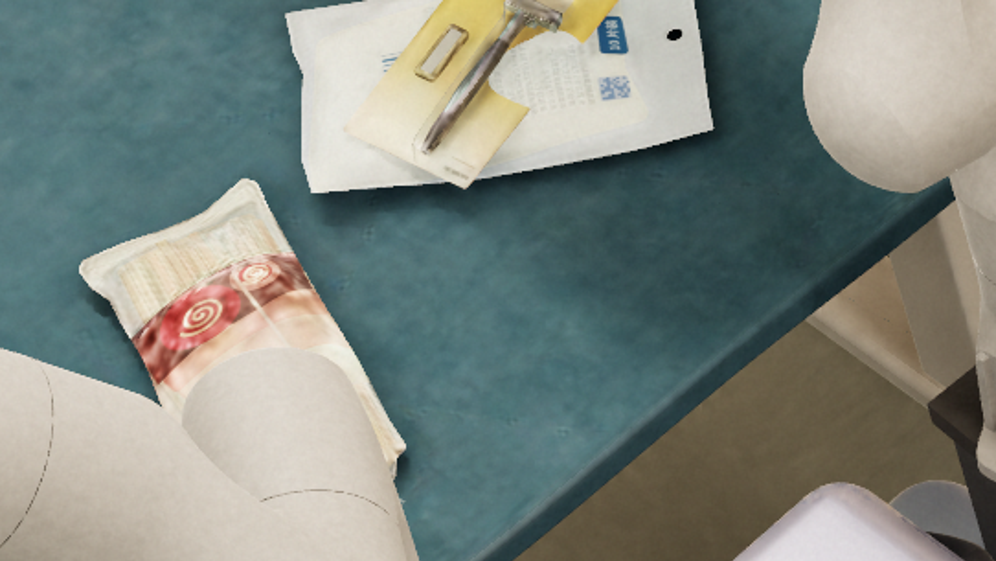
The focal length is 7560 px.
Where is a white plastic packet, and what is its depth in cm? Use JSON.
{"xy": [559, 76], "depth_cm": 457.0}
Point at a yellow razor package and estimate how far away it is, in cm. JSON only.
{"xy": [452, 87], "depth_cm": 456.3}
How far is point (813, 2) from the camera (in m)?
4.595
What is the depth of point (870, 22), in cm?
403.2
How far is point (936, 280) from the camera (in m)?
5.190
